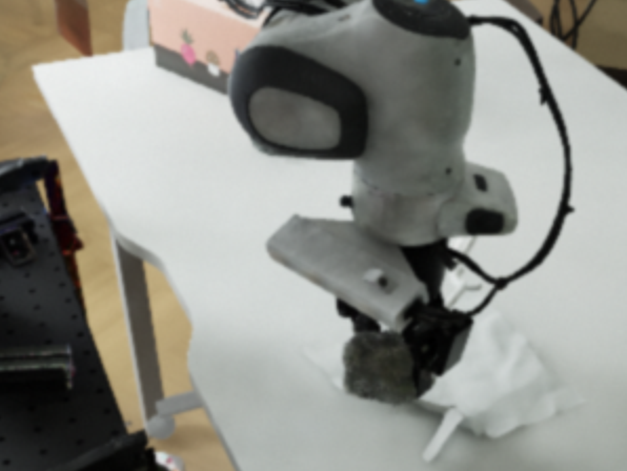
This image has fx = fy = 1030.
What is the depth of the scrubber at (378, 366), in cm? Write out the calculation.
True size ≈ 5.9 cm
Opposite edges: (378, 332), (378, 399)
Size in pixels = 399 - 332 = 67 px
Distance = focal length × true size / size in pixels = 1030 × 5.9 / 67 = 90.7 cm
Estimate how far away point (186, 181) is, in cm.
130.4
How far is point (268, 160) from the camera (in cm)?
135.6
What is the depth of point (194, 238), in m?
1.21
